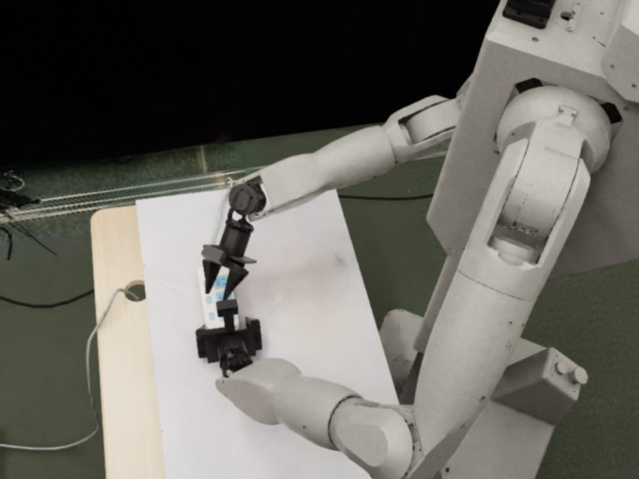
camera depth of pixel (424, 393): 3.4 feet
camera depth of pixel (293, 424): 4.0 feet
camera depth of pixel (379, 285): 8.3 feet
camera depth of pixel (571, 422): 7.5 feet
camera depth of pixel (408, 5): 8.2 feet
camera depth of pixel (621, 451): 7.4 feet
